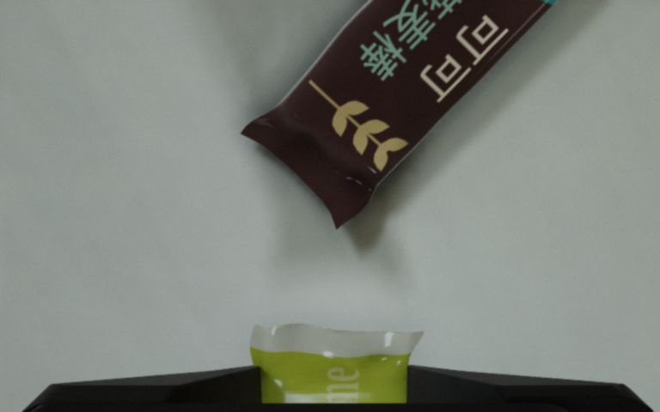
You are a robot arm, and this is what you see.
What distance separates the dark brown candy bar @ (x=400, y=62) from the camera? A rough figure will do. Around 15 cm.
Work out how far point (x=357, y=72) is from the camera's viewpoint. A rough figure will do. Around 15 cm.
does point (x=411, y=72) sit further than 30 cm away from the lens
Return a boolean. False
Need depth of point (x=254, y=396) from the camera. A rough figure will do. Around 13 cm.
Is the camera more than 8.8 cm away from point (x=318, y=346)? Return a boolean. True
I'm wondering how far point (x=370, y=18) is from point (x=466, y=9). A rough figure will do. Around 2 cm.
